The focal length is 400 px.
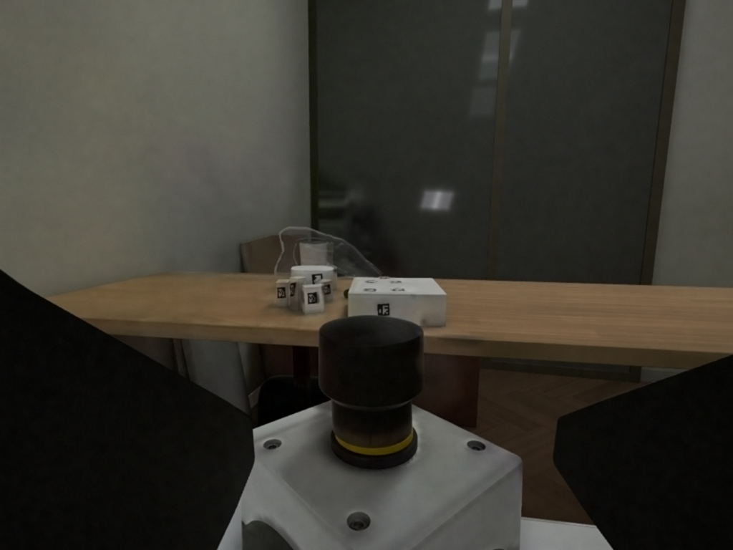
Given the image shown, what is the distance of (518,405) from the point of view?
1.817 m

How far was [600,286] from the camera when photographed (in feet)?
3.384

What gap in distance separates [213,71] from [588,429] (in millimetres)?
1652

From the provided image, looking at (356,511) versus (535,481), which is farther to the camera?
(535,481)

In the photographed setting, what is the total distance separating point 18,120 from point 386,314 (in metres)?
0.861

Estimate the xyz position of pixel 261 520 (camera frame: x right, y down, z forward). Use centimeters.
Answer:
(-3.7, 8.7, 14.0)

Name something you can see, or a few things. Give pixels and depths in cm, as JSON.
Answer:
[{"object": "white printed block", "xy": [317, 291], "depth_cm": 73.3}]

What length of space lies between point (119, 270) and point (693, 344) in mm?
1255

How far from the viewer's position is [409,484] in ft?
0.406

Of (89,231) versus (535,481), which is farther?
(535,481)

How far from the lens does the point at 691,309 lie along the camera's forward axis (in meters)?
0.780

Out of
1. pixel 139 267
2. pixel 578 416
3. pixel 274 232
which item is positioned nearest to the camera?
pixel 578 416

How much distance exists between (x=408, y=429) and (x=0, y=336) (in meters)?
0.125

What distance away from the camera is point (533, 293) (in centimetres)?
93.4

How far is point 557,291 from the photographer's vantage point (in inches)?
37.85

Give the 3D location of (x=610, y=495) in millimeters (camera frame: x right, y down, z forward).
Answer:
(43, 39, 69)

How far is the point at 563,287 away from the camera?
1.009 metres

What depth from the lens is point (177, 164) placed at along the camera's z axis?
4.158 ft
